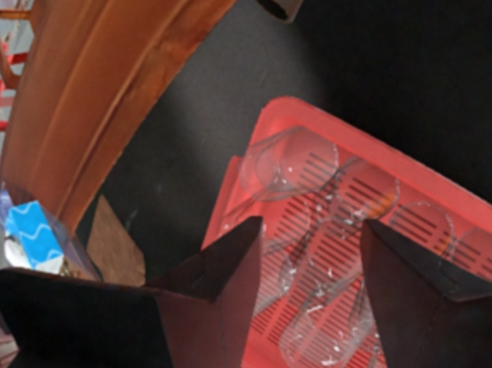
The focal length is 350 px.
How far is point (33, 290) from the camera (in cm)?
3.7
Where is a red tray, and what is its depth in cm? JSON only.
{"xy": [376, 151], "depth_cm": 19.7}
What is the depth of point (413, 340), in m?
0.067
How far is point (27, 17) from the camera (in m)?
1.085
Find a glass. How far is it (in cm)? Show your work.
Position in the image: (265, 175)
Edges: (280, 132), (295, 196)
Size in the image = sqrt((295 - 280)**2 + (196 - 132)**2) = 66 px
Real size ~ 3.8 cm
Distance from the camera = focal length * real size / size in the image = 350 * 3.8 / 66 = 20.2 cm
